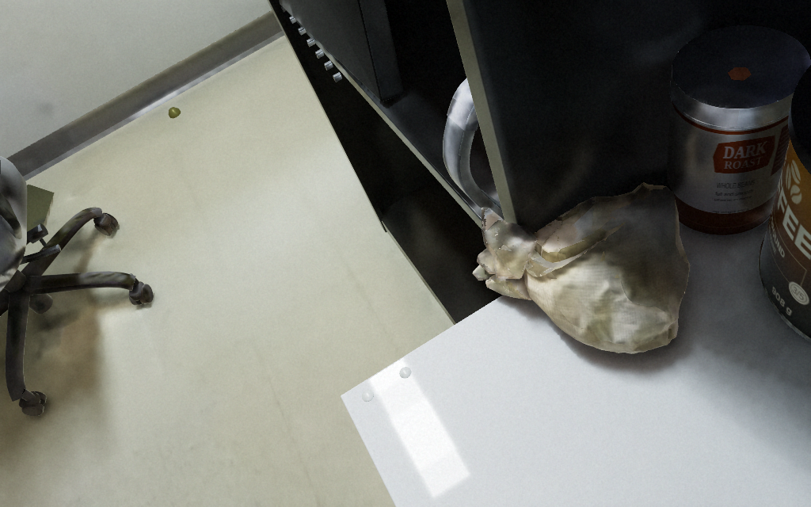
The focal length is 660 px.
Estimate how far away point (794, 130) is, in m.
0.390
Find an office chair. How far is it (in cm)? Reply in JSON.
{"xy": [32, 294], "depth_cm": 183.7}
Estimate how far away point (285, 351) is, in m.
1.642
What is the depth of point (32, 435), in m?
1.710
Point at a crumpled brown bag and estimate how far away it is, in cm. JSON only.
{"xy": [577, 280], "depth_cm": 49.6}
